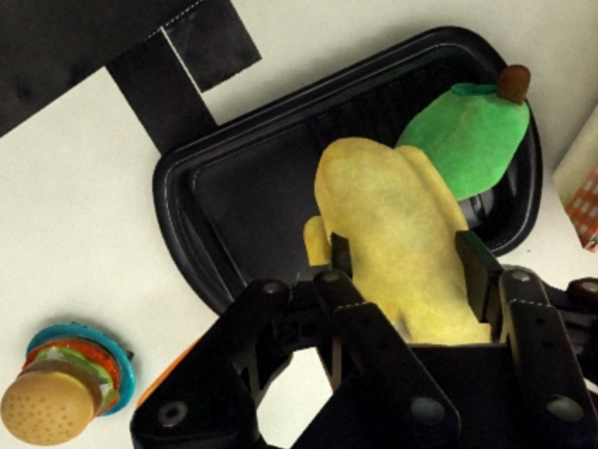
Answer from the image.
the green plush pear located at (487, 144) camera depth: 19 centimetres
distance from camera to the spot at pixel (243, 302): 11 centimetres
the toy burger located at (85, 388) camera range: 32 centimetres
